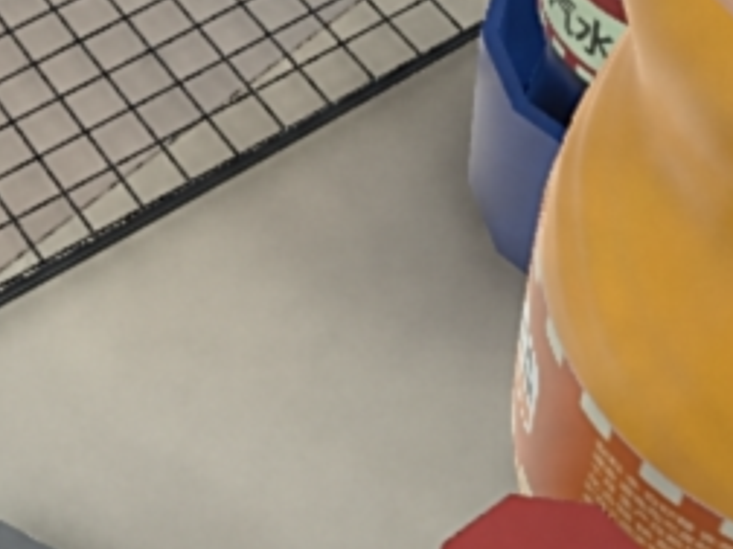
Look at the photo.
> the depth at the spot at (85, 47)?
41.7 centimeters.
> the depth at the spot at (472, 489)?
35.8 centimeters.
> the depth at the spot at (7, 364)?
37.4 centimeters.
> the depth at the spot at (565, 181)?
15.6 centimeters.
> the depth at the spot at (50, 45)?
42.1 centimeters.
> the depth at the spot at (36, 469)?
36.0 centimeters.
